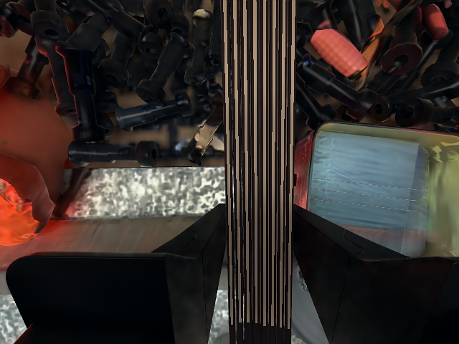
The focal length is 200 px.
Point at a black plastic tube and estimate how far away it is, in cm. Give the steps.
Position in the image: (79, 72)
Edge pixels: (75, 48), (86, 141)
Size in the image = sqrt((86 - 75)**2 + (141 - 48)**2) = 94 px
Real size ~ 7.1 cm
Depth = focal length * real size / size in the image = 200 * 7.1 / 94 = 15.1 cm
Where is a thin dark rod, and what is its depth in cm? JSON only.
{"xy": [237, 124], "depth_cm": 8.4}
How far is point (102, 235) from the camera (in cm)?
17.9
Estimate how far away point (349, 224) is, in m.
0.171
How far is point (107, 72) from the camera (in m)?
0.176
